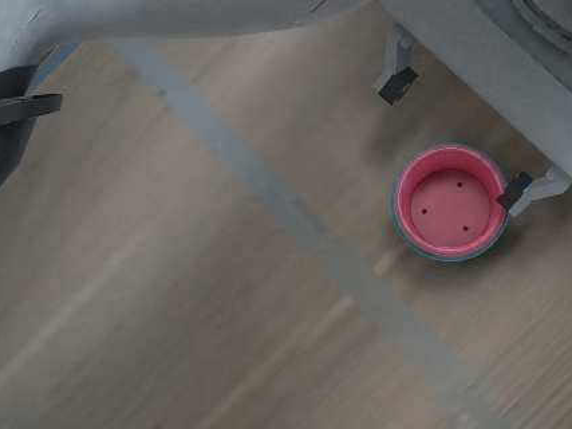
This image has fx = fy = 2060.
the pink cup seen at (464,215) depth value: 118cm
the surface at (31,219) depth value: 121cm
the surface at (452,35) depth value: 108cm
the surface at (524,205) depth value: 111cm
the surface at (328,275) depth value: 119cm
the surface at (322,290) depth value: 119cm
